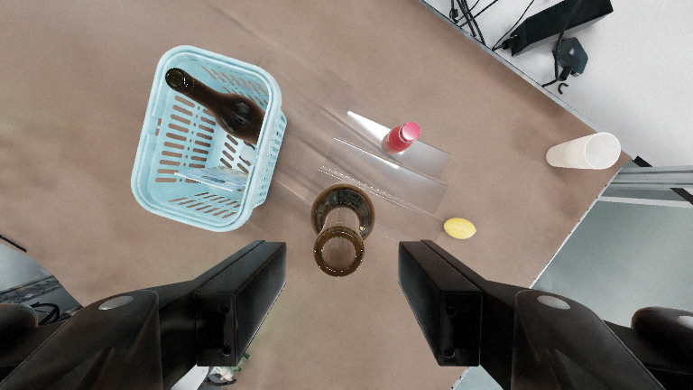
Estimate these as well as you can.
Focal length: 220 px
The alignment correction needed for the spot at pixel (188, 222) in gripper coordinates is 11.8 inches to the left and 1.7 inches down.
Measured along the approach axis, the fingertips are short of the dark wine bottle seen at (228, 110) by 11.1 inches.
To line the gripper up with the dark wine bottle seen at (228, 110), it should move 8.0 inches to the left and 6.3 inches up.
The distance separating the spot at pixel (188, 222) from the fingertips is 16.9 inches.
